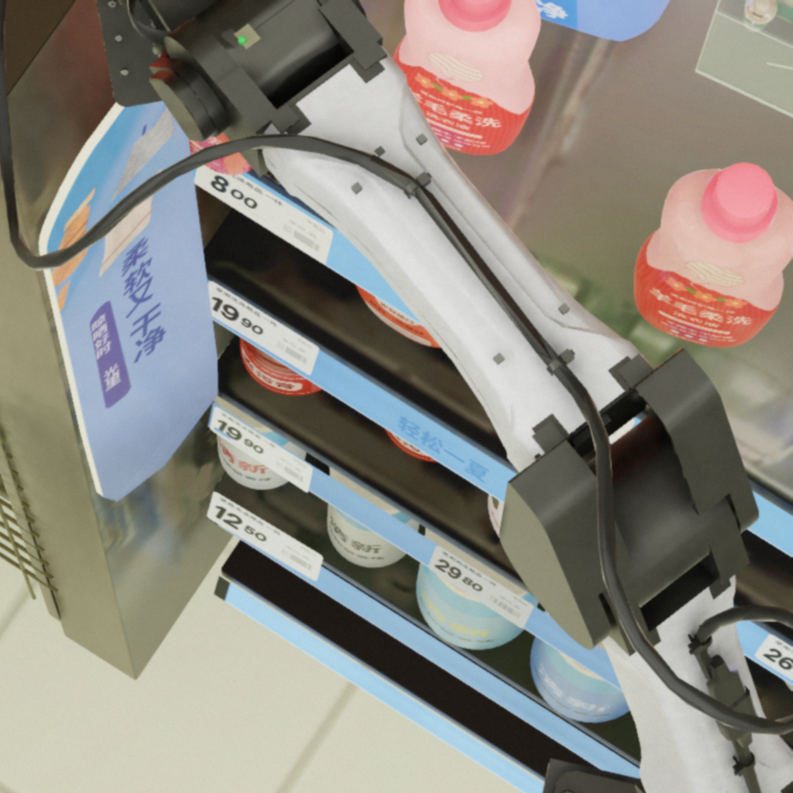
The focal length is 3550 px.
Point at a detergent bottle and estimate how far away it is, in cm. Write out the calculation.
Location: (715, 286)
Opposite edges: (648, 237), (782, 279)
Size in the image = sqrt((782 - 648)^2 + (279 - 237)^2) = 140 px
True size ≈ 7.2 cm
Depth = focal length * true size / size in the image = 3550 * 7.2 / 140 = 182.6 cm
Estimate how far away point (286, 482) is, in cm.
278.2
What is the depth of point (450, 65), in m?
1.78
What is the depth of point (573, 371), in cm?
142.5
